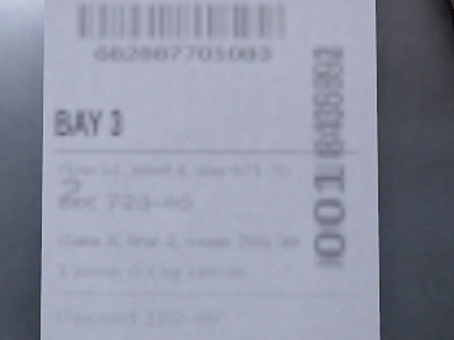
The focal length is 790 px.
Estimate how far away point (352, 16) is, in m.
0.181
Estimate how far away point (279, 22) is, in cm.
18.1
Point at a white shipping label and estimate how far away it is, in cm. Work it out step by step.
Position in the image: (199, 273)
Edges: (41, 194), (378, 194)
Span in pixels = 378 - 41 = 337 px
Physical span ≈ 7.6 cm
Depth = focal length · physical span / span in pixels = 790 · 7.6 / 337 = 17.8 cm
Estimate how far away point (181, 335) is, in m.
0.177
